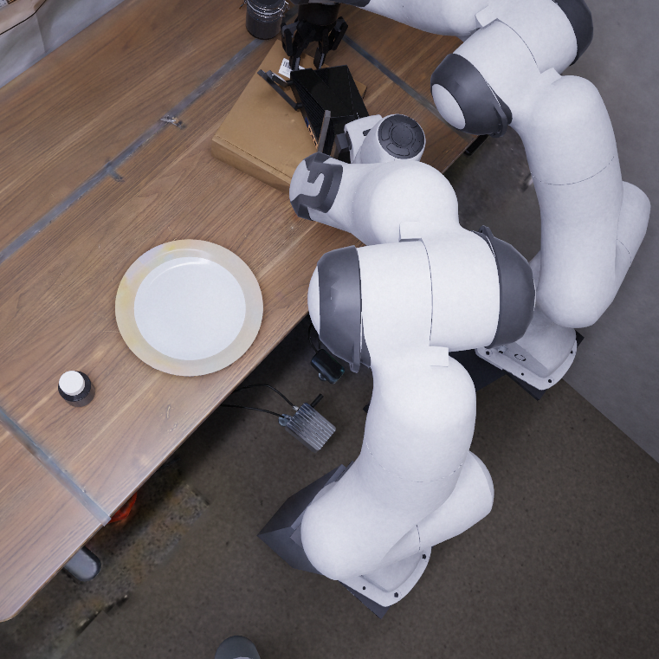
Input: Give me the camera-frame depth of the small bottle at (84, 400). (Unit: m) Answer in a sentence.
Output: Looking through the camera, the small bottle at (84, 400) is about 1.12 m away.
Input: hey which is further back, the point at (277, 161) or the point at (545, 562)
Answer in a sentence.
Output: Comparing how far the point at (277, 161) and the point at (545, 562) are from the camera, the farther is the point at (545, 562).
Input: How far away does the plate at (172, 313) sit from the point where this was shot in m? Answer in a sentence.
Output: The photo places the plate at (172, 313) at a depth of 1.23 m.
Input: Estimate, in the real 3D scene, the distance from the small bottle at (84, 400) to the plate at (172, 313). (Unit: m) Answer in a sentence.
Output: The estimated distance from the plate at (172, 313) to the small bottle at (84, 400) is 0.22 m.
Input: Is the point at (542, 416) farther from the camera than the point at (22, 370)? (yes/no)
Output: yes
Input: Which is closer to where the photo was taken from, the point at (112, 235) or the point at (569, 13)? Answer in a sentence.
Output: In the comparison between the point at (112, 235) and the point at (569, 13), the closer to the camera is the point at (569, 13).
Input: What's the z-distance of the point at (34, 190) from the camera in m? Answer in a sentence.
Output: From the lens, the point at (34, 190) is about 1.26 m away.
